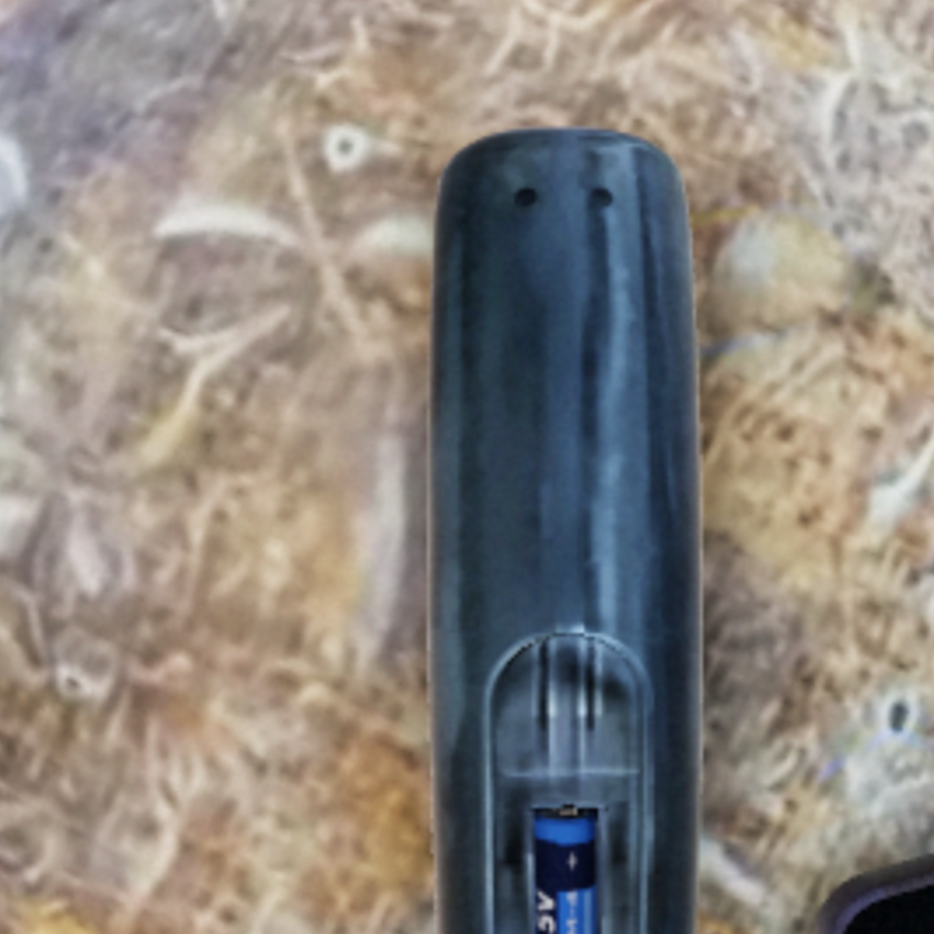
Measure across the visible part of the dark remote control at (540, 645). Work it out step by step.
Physical size ≈ 4.4 cm
Edge pixels: (426, 645), (703, 645)
Apparent size = 703 − 426 = 277 px
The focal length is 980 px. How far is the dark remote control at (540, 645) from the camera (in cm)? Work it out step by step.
Distance from the camera = focal length × physical size ÷ apparent size = 980 × 4.4 ÷ 277 = 15.6 cm
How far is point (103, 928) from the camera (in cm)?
16.8
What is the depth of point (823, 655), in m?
0.172
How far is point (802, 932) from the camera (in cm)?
16.8
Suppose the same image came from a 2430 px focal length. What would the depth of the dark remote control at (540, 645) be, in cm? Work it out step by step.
Distance from the camera = focal length × physical size ÷ apparent size = 2430 × 4.4 ÷ 277 = 38.6 cm
